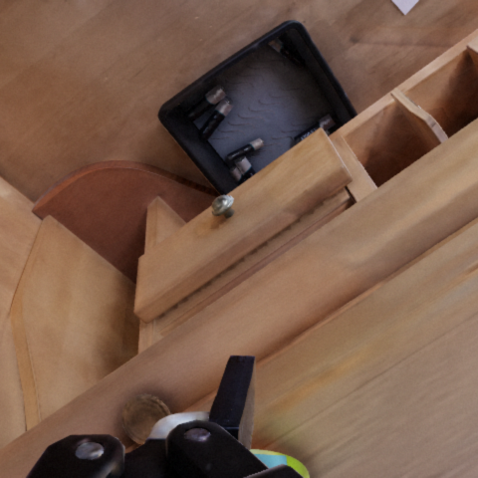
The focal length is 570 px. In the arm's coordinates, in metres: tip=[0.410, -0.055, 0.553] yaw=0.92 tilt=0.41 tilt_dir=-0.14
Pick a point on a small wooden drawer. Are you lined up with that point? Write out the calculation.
Small wooden drawer: pixel (206, 234)
Spot straight below the gripper: (236, 14)
Offset right in the image ≈ -0.045 m
Offset up in the image ≈ -0.139 m
Image right, in the arm's axes = (cos(yaw), sin(yaw)) = (cos(0.92), sin(0.92)) = (0.606, 0.796)
Image up, in the arm's axes = (-sin(yaw), cos(yaw)) = (-0.796, 0.606)
Move = offset right × image right + offset up × image up = -0.045 × (0.606, 0.796) + (-0.139) × (-0.796, 0.606) = (0.083, -0.120) m
New position = tip + move = (0.410, -0.055) + (0.083, -0.120) = (0.493, -0.175) m
Distance to move = √(0.083² + (-0.120)²) = 0.146 m
Lined up (within 0.02 m)? 0.146 ≥ 0.02, so no
